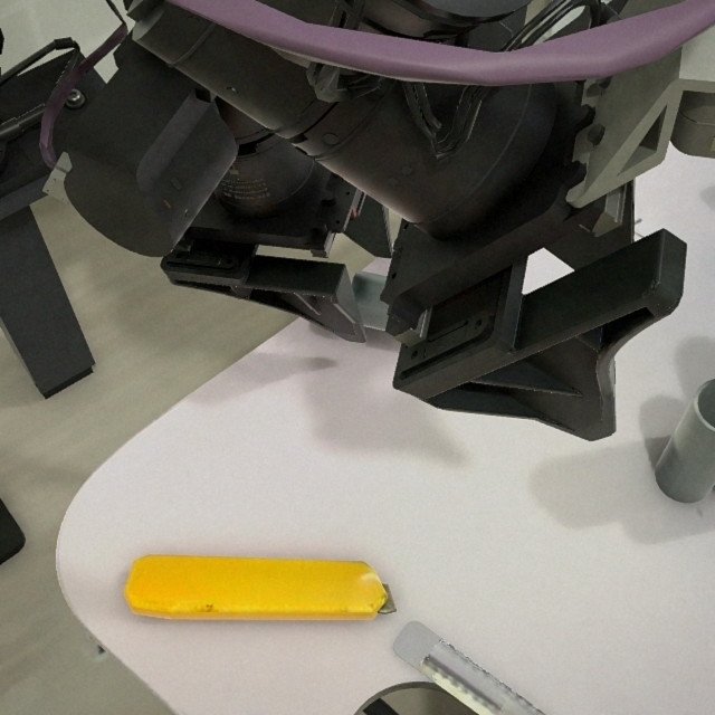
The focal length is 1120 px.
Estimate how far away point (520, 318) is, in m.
0.318
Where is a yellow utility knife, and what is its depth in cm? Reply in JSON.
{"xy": [302, 583], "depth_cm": 59.5}
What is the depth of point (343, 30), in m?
0.185
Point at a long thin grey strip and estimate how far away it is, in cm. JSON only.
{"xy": [429, 651], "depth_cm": 59.0}
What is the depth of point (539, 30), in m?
0.267
